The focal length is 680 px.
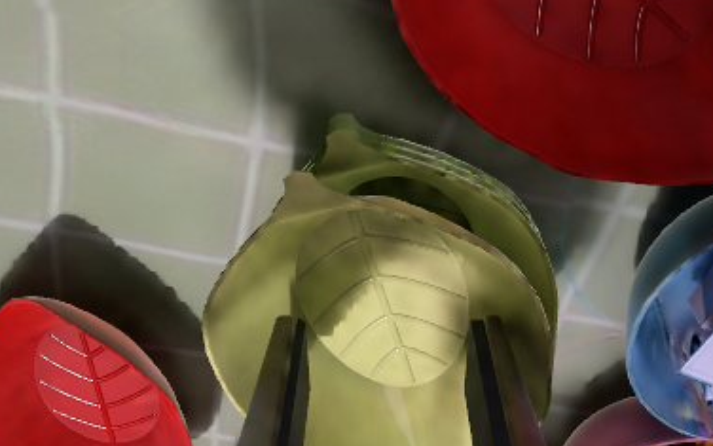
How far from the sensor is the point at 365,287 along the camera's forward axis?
160mm

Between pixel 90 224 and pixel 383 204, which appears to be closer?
pixel 383 204

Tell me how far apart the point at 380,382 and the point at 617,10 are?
107 mm

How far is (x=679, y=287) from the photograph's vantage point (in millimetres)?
195

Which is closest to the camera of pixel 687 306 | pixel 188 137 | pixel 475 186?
pixel 475 186

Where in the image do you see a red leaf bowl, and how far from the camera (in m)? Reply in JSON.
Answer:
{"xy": [42, 374], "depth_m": 0.225}

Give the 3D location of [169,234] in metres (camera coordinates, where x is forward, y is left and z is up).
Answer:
(0.194, 0.053, -0.003)

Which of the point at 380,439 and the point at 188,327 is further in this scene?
the point at 188,327

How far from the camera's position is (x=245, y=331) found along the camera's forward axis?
0.152 metres

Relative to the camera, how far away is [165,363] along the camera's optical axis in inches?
8.85

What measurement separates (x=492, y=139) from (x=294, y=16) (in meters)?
0.057

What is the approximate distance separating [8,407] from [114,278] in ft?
0.209

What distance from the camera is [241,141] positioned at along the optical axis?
17.6 centimetres

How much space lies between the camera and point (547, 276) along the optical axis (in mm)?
155

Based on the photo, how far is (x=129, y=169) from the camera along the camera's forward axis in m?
0.182

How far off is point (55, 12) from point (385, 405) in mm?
125

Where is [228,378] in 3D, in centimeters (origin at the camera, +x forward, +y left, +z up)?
(15.0, 2.8, -3.5)

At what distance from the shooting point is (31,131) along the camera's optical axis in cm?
17.7
